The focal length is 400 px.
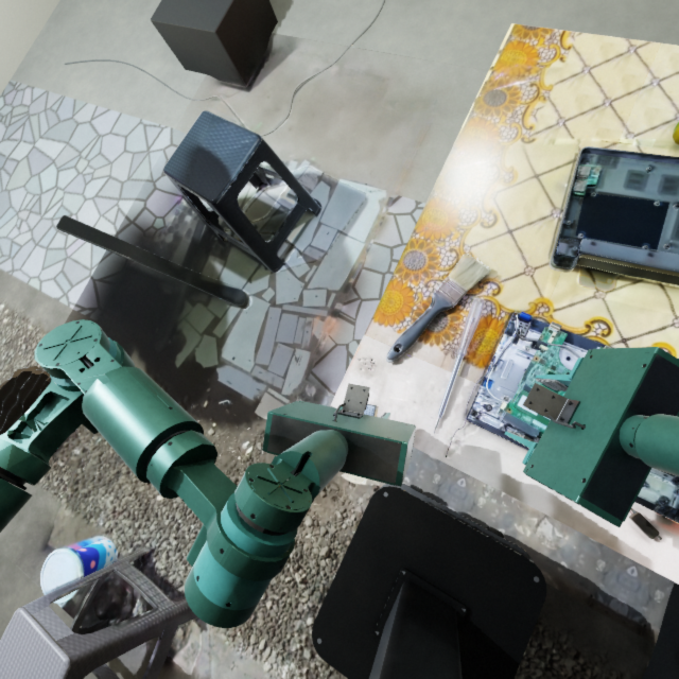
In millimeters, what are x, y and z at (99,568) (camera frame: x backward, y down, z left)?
(-1555, 898, 944)

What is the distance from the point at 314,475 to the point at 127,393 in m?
0.17

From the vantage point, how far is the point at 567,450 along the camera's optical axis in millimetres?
371

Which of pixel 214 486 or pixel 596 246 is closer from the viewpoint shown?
pixel 214 486

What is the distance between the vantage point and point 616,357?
0.38 metres

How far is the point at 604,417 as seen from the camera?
1.149 feet

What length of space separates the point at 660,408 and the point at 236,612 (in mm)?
368

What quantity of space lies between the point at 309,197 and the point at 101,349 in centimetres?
142.5

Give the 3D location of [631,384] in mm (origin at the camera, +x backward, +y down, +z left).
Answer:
(-342, 39, -252)

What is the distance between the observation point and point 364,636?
1.01m

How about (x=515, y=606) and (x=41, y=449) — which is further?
(x=515, y=606)

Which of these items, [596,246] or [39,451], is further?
[596,246]

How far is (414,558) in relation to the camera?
102.5 cm

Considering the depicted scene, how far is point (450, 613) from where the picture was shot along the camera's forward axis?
3.040 feet

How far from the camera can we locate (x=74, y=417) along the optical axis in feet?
1.32

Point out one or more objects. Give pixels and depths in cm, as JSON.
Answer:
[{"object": "black plastic stool", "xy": [222, 156], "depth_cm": 135.0}, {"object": "flat paintbrush", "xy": [468, 268], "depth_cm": 60.5}, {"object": "gray-brown stool", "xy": [75, 657], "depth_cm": 109.1}, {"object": "gray laptop bottom cover", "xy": [636, 229], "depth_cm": 53.7}, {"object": "clear handled screwdriver", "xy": [475, 306], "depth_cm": 58.1}, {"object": "open laptop casing", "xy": [489, 408], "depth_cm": 55.0}]

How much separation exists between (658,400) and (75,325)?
551 mm

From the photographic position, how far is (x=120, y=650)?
3.960 feet
